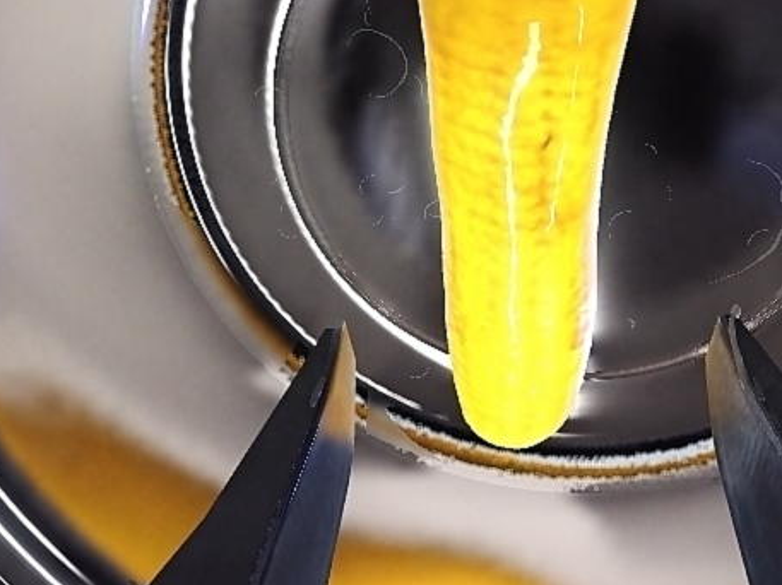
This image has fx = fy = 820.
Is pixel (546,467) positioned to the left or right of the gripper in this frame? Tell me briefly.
The answer is right.
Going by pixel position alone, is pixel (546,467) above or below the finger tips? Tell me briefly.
In the image, pixel (546,467) is below the finger tips.
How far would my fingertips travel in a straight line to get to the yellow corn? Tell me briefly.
3.9 cm, roughly.
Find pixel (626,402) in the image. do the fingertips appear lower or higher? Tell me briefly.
In the image, the fingertips appear higher than pixel (626,402).
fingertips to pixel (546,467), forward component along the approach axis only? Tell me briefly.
Still 2.9 cm.
